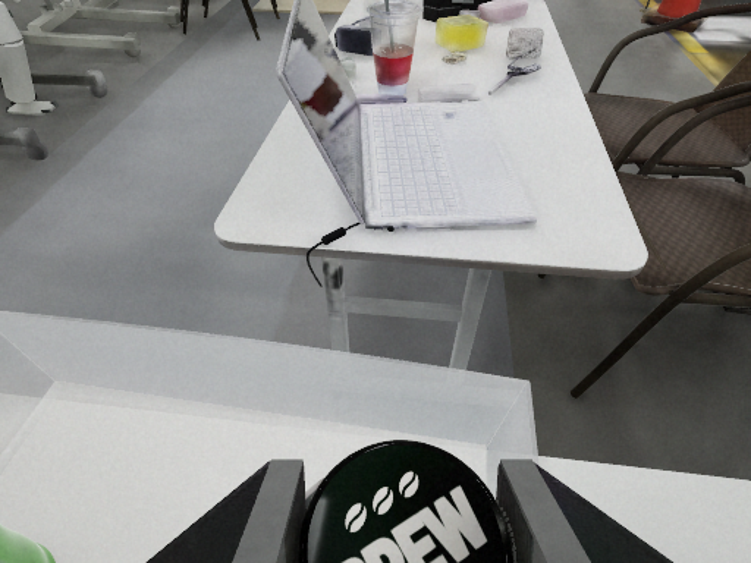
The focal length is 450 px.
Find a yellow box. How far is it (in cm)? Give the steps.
Position in the image: (467, 27)
Edges: (434, 36), (486, 29)
Span in the image = sqrt((486 - 434)^2 + (36 - 29)^2) = 52 px
Actual span ≈ 12.5 cm
Depth = focal length * actual span / span in the image = 450 * 12.5 / 52 = 108.2 cm
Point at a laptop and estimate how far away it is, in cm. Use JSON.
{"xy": [390, 153], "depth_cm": 74.9}
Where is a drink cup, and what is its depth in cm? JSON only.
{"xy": [387, 30], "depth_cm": 82.2}
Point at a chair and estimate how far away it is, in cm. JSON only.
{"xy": [700, 255], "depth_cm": 100.0}
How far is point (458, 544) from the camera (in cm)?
7.4
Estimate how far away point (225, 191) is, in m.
1.865
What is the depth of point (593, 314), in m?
1.404
